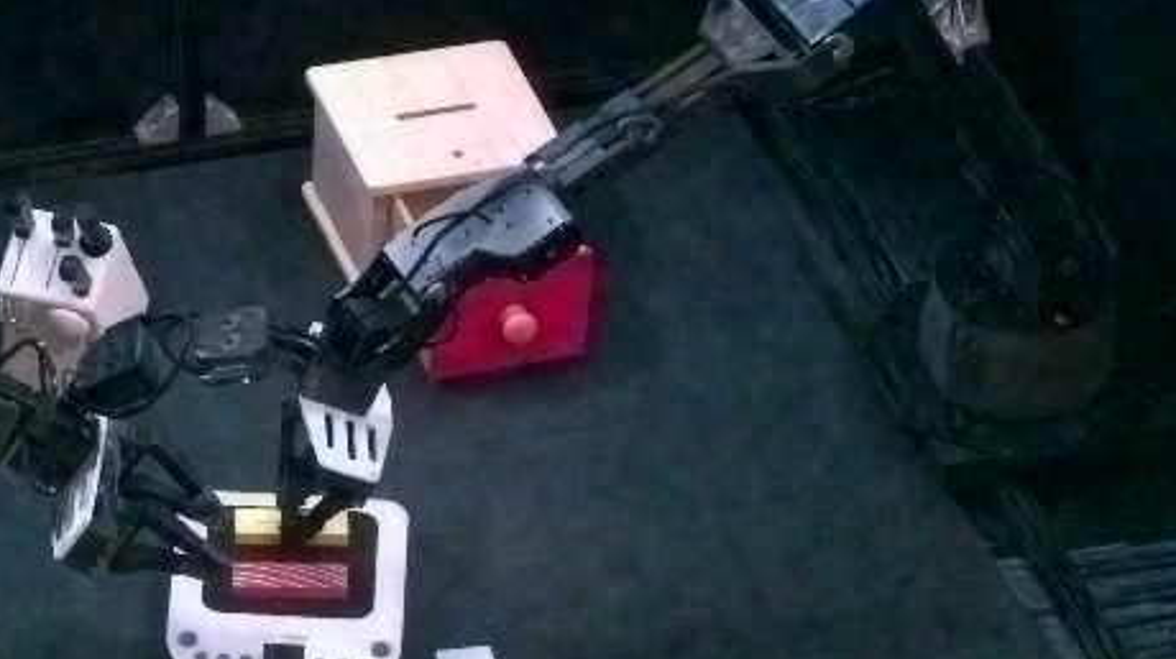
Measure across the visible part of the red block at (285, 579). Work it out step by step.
Physical span ≈ 7.5 cm
Endpoints: (233, 579), (347, 579)
Span in the image = 347 - 233 = 114 px
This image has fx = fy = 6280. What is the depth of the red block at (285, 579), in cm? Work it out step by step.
Depth = focal length · physical span / span in the image = 6280 · 7.5 / 114 = 413.2 cm
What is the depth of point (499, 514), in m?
4.26
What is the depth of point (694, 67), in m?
4.05
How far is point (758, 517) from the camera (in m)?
4.26
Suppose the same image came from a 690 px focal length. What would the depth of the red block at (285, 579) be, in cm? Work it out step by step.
Depth = focal length · physical span / span in the image = 690 · 7.5 / 114 = 45.4 cm
